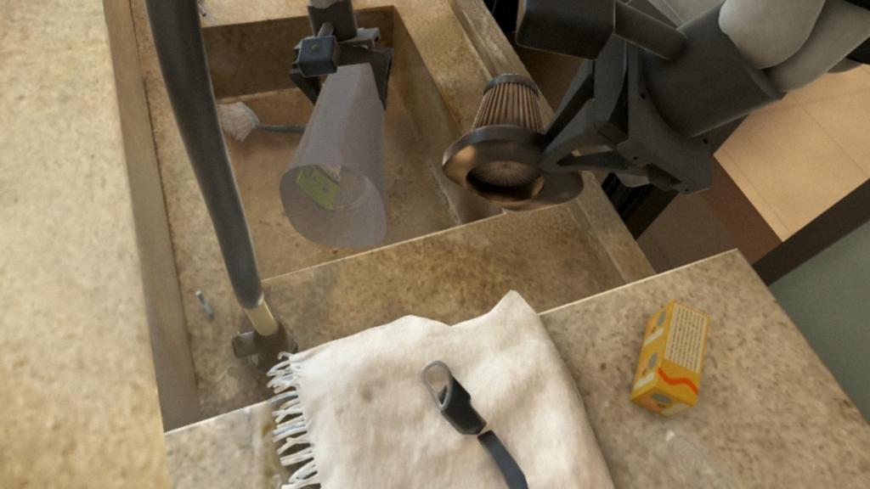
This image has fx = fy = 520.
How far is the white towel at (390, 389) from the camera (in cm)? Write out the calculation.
True span ≈ 22.1 cm
Edges: (274, 389), (576, 389)
Span in pixels = 576 - 274 = 302 px
Distance from the camera = focal length * true span / span in pixels = 520 * 22.1 / 302 = 38.1 cm
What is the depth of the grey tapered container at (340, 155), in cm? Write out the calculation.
True span ≈ 11.1 cm
Edges: (293, 157), (383, 154)
Span in pixels = sqrt((383 - 293)^2 + (157 - 154)^2) = 90 px
Distance from the camera = focal length * true span / span in pixels = 520 * 11.1 / 90 = 64.1 cm
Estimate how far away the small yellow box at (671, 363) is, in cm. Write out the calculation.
True span ≈ 8.8 cm
Edges: (660, 414), (685, 305)
Span in pixels = sqrt((685 - 660)^2 + (414 - 305)^2) = 112 px
Distance from the camera = focal length * true span / span in pixels = 520 * 8.8 / 112 = 40.9 cm
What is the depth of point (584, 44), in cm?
24.4
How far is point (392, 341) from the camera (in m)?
0.41
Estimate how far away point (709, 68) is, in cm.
25.0
